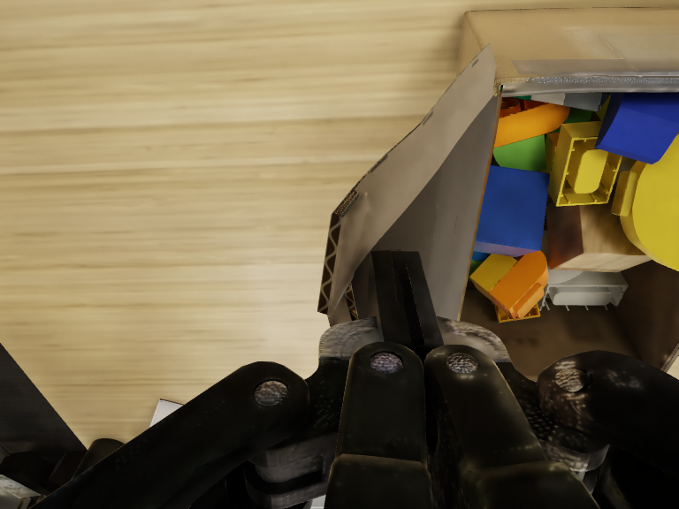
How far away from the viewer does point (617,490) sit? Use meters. Approximately 0.078m
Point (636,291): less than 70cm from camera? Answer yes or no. Yes
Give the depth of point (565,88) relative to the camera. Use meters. Approximately 0.212m
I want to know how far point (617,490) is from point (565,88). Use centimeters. Approximately 18.3cm
